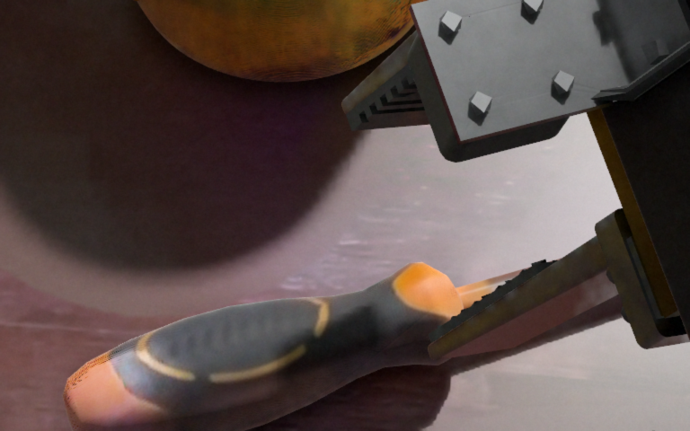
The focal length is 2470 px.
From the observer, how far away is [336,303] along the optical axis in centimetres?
56.8

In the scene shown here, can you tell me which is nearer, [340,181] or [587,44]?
[587,44]

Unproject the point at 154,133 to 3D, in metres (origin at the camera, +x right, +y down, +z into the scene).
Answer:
(-0.048, -0.021, 0.620)

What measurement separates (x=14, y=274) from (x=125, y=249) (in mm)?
27

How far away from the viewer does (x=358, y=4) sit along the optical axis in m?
0.593

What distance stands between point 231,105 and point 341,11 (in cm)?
4.7

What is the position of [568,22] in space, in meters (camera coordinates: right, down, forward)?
(0.040, -0.035, 0.445)

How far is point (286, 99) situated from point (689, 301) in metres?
0.203

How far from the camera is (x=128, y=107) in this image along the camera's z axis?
624 mm

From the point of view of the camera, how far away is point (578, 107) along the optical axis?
17.29 inches

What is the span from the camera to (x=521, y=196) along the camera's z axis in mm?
608

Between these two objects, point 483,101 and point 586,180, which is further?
point 586,180

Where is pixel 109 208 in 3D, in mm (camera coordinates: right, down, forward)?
(-58, -2, 610)

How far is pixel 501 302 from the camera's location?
495 millimetres

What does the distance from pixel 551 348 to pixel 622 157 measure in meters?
0.143

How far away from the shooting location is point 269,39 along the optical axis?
59.8cm

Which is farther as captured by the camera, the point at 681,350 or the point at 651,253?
the point at 681,350

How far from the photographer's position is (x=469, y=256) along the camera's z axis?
0.601m

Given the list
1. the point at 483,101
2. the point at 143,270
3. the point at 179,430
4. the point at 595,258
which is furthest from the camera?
the point at 143,270

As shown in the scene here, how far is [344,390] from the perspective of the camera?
22.99 inches

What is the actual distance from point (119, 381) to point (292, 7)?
10.0cm

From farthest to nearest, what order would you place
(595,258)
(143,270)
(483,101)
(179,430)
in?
(143,270)
(179,430)
(595,258)
(483,101)
